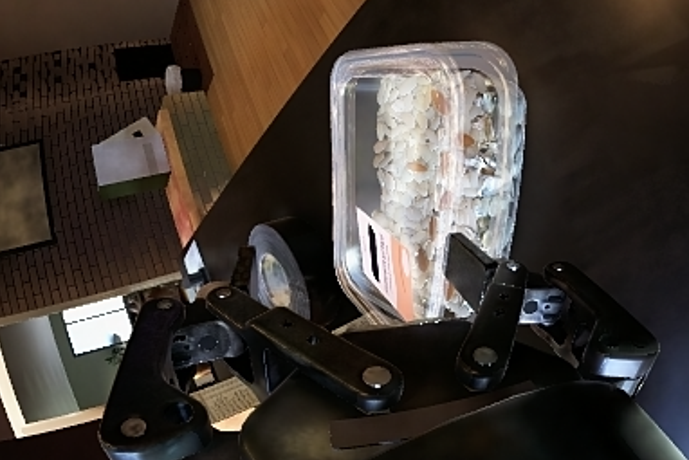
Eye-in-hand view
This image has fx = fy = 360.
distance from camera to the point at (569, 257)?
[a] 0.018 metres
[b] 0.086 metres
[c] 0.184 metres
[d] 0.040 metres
c
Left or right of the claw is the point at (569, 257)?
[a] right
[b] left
a
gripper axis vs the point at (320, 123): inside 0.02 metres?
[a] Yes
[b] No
b
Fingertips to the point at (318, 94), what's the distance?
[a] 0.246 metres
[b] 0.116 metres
a
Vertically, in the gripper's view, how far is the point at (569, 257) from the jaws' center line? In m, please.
0.020 metres down
